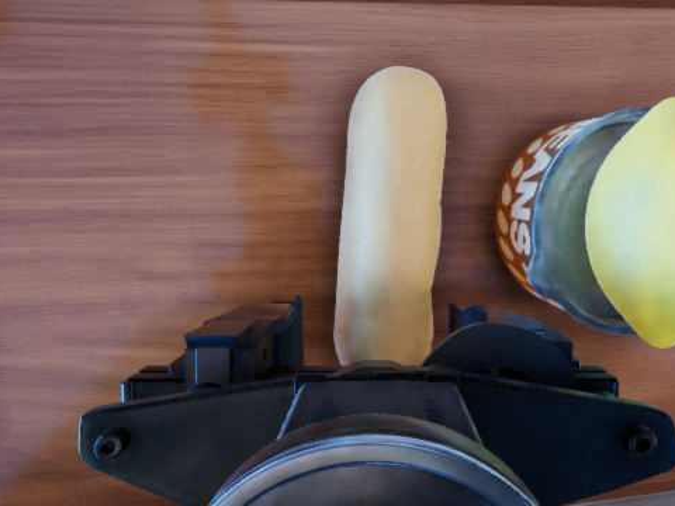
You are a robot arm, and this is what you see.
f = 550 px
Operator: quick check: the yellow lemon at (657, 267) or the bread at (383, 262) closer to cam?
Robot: The yellow lemon is closer to the camera.
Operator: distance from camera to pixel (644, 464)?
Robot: Estimated at 3.5 in.
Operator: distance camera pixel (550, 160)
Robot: Roughly 6.0 in.
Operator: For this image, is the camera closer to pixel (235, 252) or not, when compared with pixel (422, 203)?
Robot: no
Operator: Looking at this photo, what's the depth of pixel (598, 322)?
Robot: About 6.1 in from the camera.
